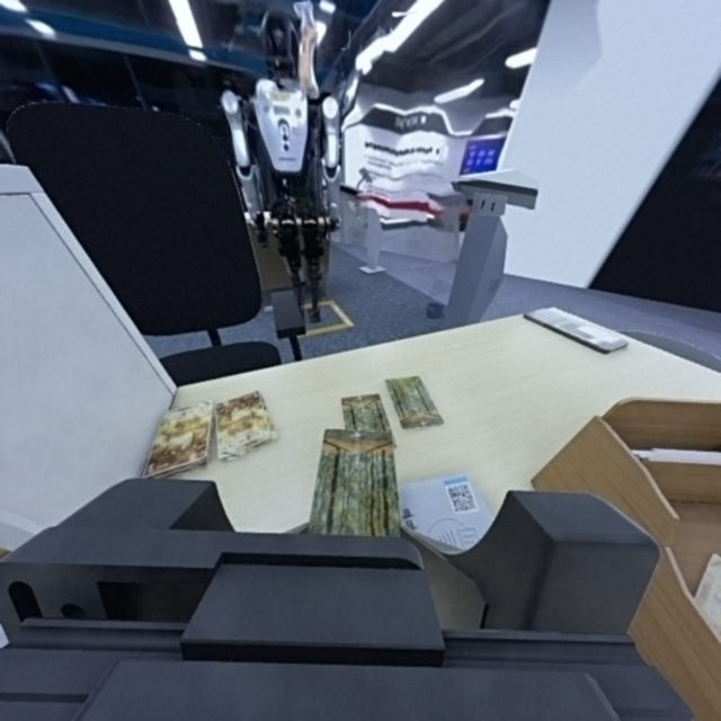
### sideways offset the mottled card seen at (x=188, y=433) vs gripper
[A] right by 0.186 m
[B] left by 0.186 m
B

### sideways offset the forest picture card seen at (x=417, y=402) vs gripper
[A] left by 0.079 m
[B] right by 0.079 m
B

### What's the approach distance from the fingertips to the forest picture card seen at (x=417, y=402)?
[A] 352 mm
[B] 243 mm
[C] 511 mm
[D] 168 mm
D

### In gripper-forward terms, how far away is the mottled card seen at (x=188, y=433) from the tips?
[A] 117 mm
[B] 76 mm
A

